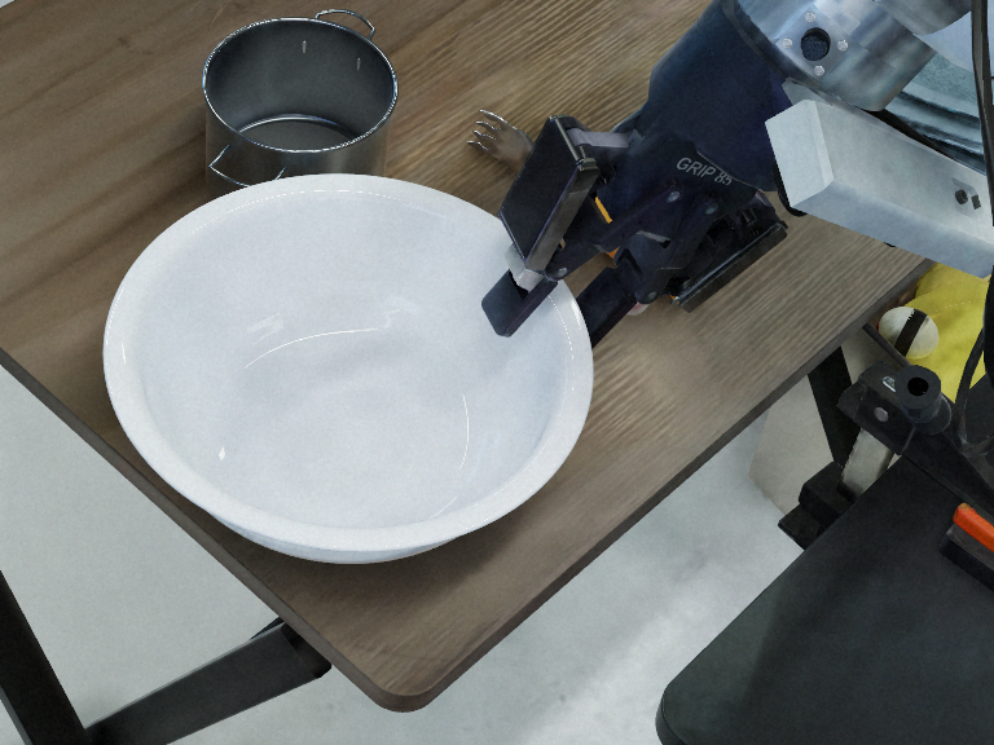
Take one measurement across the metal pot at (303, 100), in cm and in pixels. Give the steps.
Actual size ≈ 9.4 cm
Edges: (205, 113), (398, 87)
Size in the image = √((398 − 205)² + (113 − 87)²) = 195 px
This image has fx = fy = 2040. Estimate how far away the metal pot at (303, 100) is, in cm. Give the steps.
Distance from the camera = focal length × actual size / size in the image = 2040 × 9.4 / 195 = 98.3 cm
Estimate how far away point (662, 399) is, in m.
0.970
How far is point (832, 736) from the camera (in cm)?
82.6
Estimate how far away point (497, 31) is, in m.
1.122
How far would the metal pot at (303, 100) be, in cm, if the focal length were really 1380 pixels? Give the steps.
Distance from the camera = focal length × actual size / size in the image = 1380 × 9.4 / 195 = 66.5 cm
